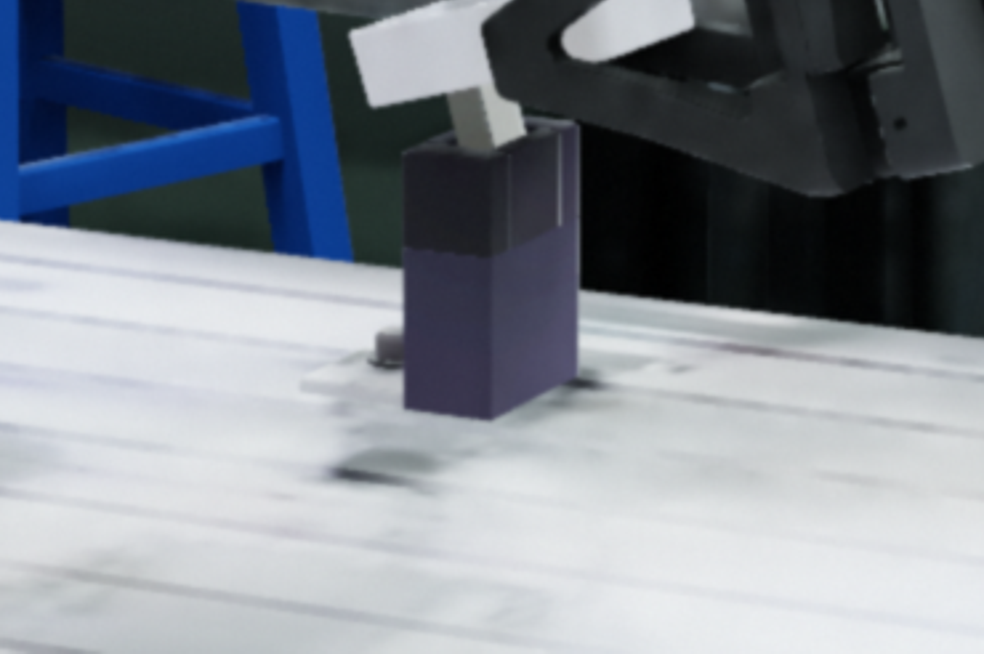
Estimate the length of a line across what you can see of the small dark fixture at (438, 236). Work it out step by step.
Real size ≈ 5.1 cm
Edge pixels: (438, 136), (438, 414)
Size in the image = 414 - 136 = 278 px
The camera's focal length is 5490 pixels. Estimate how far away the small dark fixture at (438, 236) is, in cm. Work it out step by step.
Depth = focal length · real size / size in the image = 5490 · 5.1 / 278 = 100.7 cm
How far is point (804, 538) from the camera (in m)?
0.945
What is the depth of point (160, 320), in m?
1.080
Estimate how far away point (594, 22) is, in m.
0.987
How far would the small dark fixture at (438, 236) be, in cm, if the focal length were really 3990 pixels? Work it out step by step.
Depth = focal length · real size / size in the image = 3990 · 5.1 / 278 = 73.2 cm
